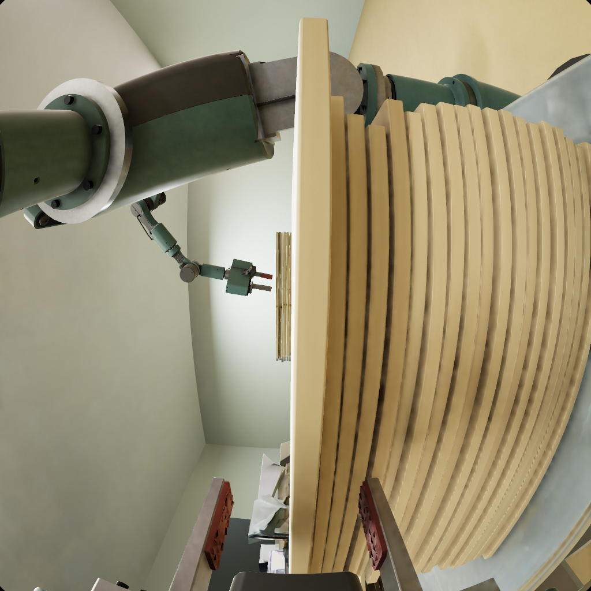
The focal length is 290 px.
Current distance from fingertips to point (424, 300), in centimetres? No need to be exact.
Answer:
11 centimetres.
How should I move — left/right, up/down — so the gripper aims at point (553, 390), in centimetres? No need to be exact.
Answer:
17 centimetres to the right, 3 centimetres up.
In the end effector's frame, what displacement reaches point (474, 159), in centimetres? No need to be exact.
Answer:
9 centimetres to the right, 16 centimetres up, 3 centimetres forward.
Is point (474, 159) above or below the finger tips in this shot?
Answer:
Above.
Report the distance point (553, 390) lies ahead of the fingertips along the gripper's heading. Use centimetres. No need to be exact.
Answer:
2 centimetres.
